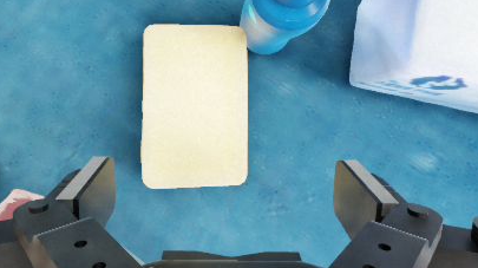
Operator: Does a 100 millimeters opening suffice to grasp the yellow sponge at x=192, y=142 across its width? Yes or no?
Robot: Yes.
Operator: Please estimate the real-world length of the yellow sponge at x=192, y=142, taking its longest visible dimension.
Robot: 108 millimeters.
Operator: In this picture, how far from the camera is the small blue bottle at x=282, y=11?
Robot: 183 millimeters.
